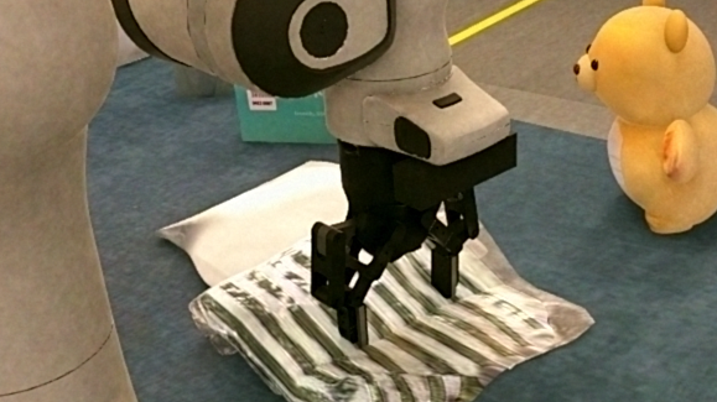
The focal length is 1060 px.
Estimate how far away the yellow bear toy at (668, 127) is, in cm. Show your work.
True span ≈ 19.8 cm
Edge pixels: (623, 11), (704, 220)
Span in the image = √((704 − 623)² + (220 − 11)²) = 224 px
Depth = focal length × true span / span in the image = 1060 × 19.8 / 224 = 93.7 cm
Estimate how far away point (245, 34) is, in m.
0.587
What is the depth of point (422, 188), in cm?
66.6
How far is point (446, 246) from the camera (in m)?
0.806
